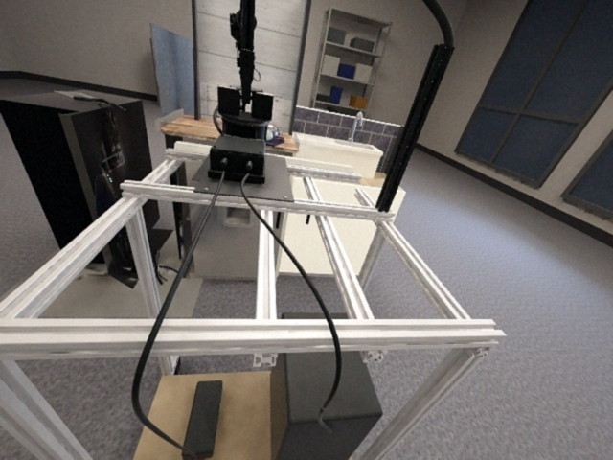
1. Need to know if the surface at [102, 370] is further from the camera than the surface at [281, 266]. Write 1 for yes and 0 for no.
0
2. Need to know if the surface at [301, 256] is further from the camera than the surface at [139, 207]. Write 1 for yes and 0 for no.
1
3. Need to know if the surface at [397, 458] is further from the camera than the surface at [509, 299]. Write 1 for yes and 0 for no.
0
4. Let me know whether the surface at [241, 381] is farther from the camera than 34 cm. Write 1 for yes and 0 for no.
1
5. I'm wondering how far the surface at [397, 458] is from the surface at [509, 299]. A rough figure will do.
roughly 110 cm
